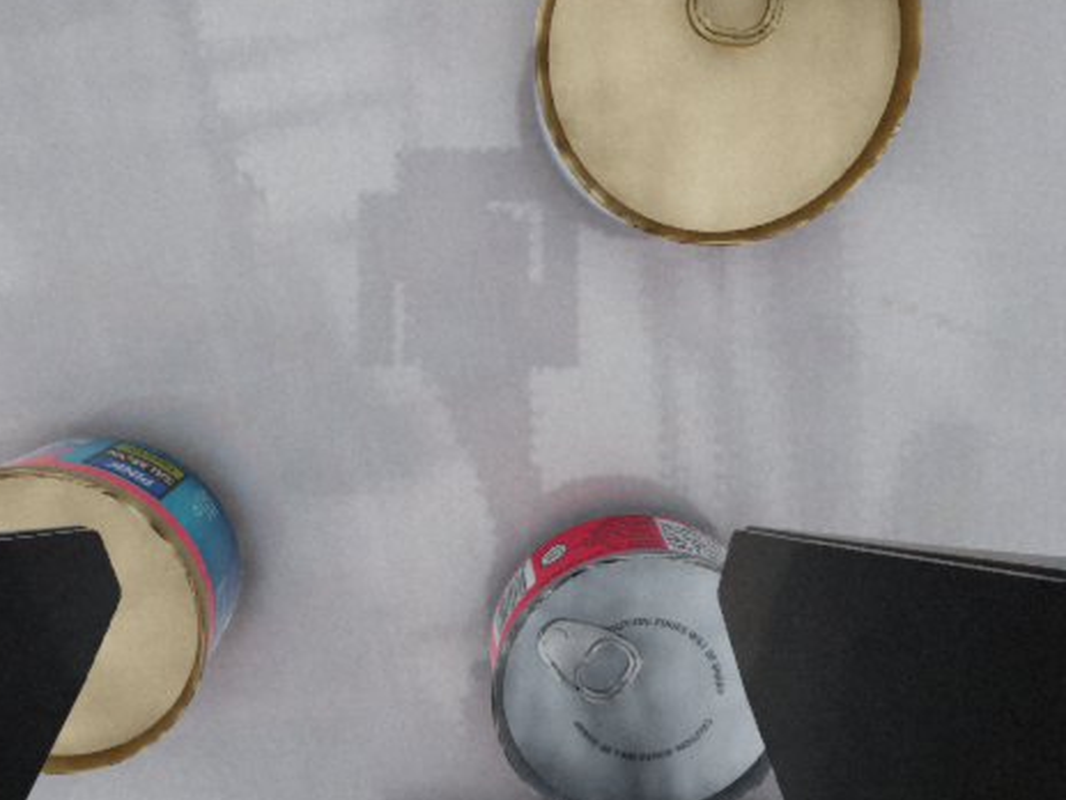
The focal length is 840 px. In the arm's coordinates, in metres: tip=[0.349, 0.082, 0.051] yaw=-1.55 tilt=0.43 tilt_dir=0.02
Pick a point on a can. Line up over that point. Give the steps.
Can: pixel (120, 472)
Going straight down, the gripper lands at: (454, 360)
Error right in the picture ≈ -0.087 m
Error up in the picture ≈ -0.024 m
Picture right, in the arm's axes = (cos(yaw), sin(yaw)) = (cos(-1.55), sin(-1.55)) = (0.021, -1.000)
Picture up, in the arm's axes = (-sin(yaw), cos(yaw)) = (1.000, 0.021)
Move = error right × picture right + error up × picture up = -0.087 × (0.021, -1.000) + (-0.024) × (1.000, 0.021) = (-0.026, 0.086) m
New position = tip + move = (0.349, 0.082) + (-0.026, 0.086) = (0.323, 0.168) m
Distance to move = √((-0.026)² + 0.086²) = 0.090 m
Lined up before the move (within 0.02 m)? 0.090 ≥ 0.02, so no
